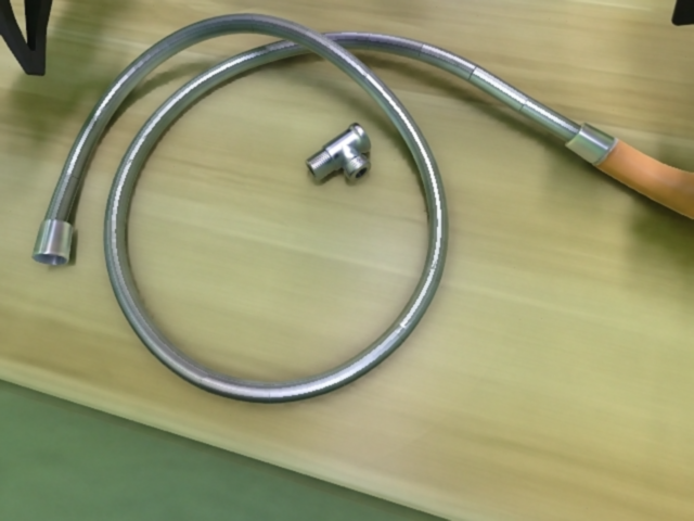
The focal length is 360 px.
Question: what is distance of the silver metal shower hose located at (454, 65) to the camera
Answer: around 0.304m

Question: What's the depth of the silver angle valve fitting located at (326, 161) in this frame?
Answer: around 0.295m

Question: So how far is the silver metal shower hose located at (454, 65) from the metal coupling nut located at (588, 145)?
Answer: around 0.125m

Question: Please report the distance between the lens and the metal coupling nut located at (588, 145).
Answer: around 0.283m

